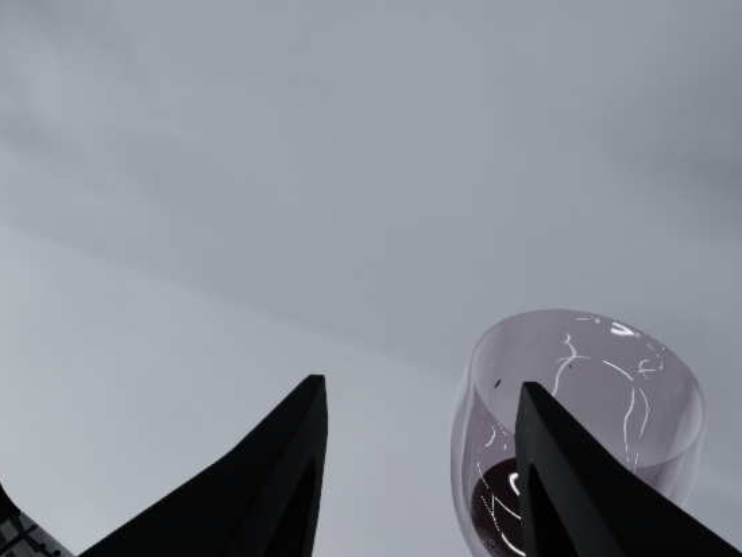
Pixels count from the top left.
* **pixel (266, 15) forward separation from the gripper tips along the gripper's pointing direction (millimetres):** 186
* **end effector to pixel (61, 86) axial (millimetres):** 281
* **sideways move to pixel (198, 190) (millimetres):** 123 left
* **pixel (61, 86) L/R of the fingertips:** left
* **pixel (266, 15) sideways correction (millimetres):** 67 left
